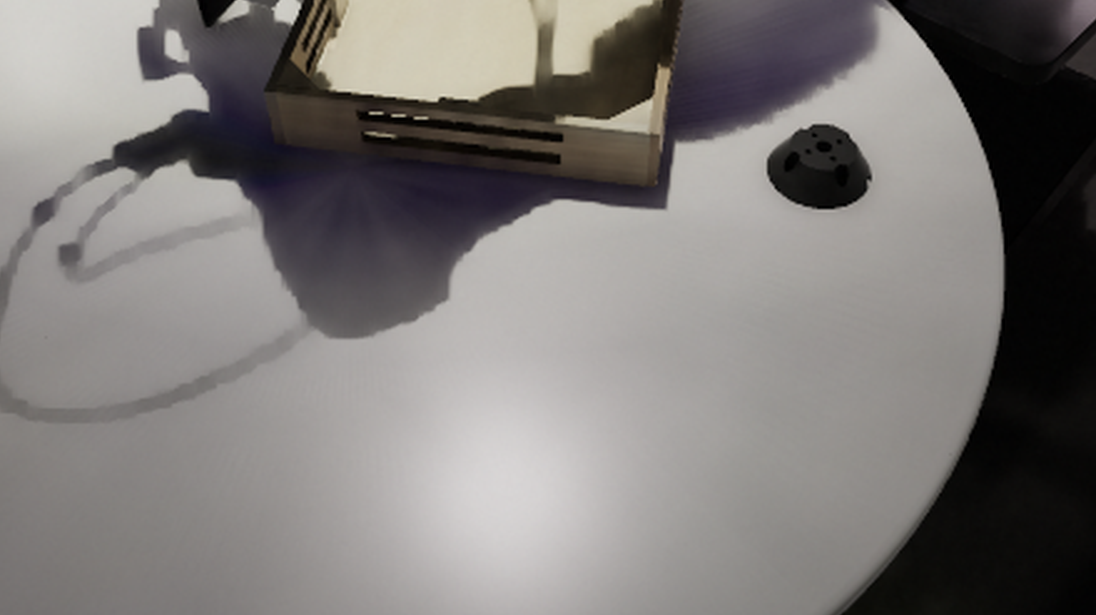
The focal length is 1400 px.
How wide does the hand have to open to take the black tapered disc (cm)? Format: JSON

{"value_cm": 6.2}

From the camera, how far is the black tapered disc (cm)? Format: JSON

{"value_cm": 97.5}

